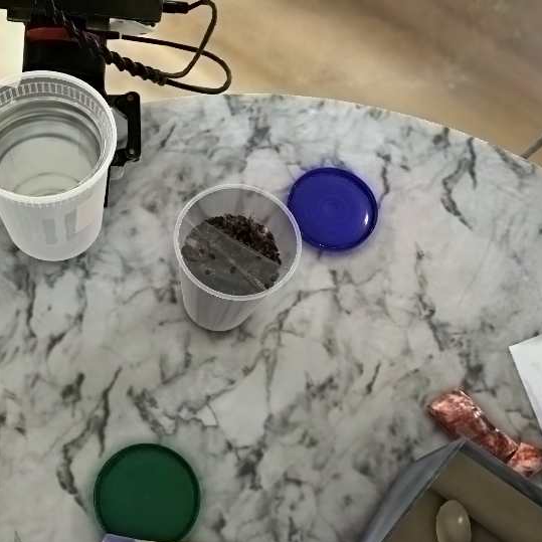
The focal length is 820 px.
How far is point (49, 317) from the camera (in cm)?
72.2
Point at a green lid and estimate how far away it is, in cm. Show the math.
Location: (163, 504)
Opposite edges: (94, 484), (200, 499)
Size in pixels = sqrt((200 - 94)**2 + (499 - 484)**2) = 107 px
True size ~ 8.8 cm
Depth = focal length * true size / size in pixels = 820 * 8.8 / 107 = 67.4 cm
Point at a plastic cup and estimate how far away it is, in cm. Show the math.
Location: (236, 280)
Opposite edges: (182, 292), (280, 202)
Size in pixels = sqrt((280 - 182)**2 + (292 - 202)**2) = 133 px
True size ~ 10.8 cm
Depth = focal length * true size / size in pixels = 820 * 10.8 / 133 = 66.6 cm
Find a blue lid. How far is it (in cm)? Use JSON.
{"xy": [330, 209], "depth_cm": 77.8}
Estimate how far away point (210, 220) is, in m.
0.668
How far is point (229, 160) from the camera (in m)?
0.795
